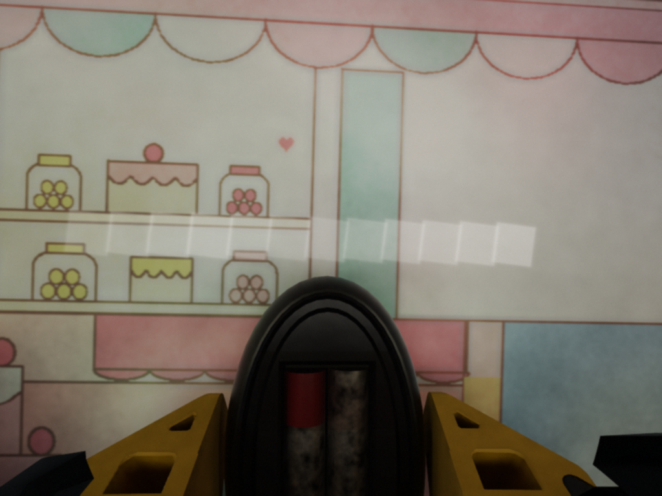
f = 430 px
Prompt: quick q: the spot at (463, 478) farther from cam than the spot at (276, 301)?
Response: no

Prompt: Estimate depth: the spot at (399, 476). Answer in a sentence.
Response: The spot at (399, 476) lies at roughly 101 millimeters from the camera.

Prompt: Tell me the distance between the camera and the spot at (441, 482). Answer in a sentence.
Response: The image puts the spot at (441, 482) at a depth of 94 millimeters.

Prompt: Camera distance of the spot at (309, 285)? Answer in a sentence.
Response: The spot at (309, 285) appears at a camera distance of 104 millimeters.

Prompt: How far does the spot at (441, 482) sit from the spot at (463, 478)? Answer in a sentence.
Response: The spot at (441, 482) lies at a distance from the spot at (463, 478) of about 15 millimeters.

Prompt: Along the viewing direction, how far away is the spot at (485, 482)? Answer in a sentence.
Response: The spot at (485, 482) lies at roughly 97 millimeters from the camera.

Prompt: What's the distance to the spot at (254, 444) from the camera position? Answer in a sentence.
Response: The camera sees the spot at (254, 444) at a depth of 100 millimeters.

